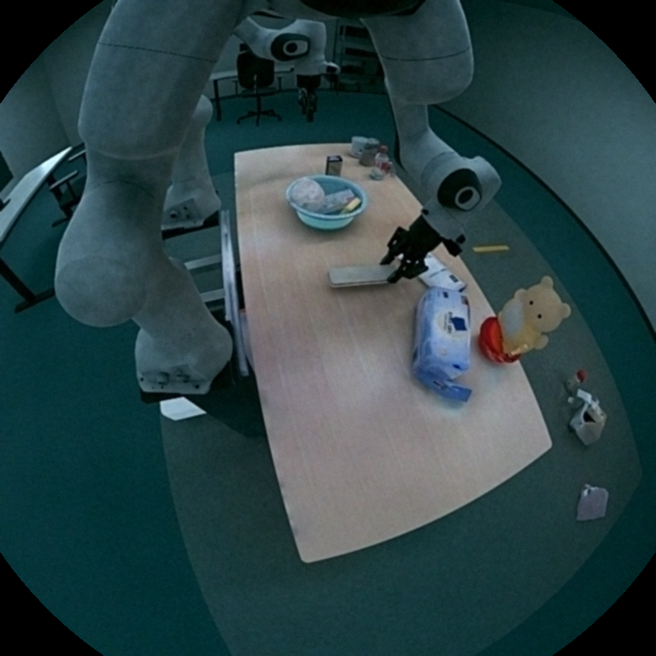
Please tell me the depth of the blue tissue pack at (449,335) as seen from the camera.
20.1 in
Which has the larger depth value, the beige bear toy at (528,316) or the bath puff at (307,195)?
the bath puff
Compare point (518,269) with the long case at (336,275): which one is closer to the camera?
the long case at (336,275)
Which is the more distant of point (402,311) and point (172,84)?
point (402,311)
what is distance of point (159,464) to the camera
39.8 in
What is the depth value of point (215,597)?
28.3 in
